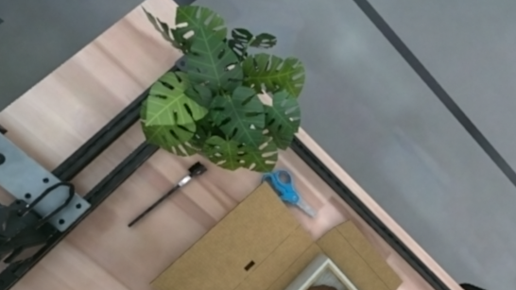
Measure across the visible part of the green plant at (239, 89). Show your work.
Actual span: about 18.0 cm
Endpoints: (153, 84), (299, 93)
Span in the image = sqrt((299 - 153)^2 + (93 - 84)^2) = 146 px
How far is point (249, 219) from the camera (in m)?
0.426
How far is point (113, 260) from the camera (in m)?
0.417
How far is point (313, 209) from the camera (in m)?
0.502
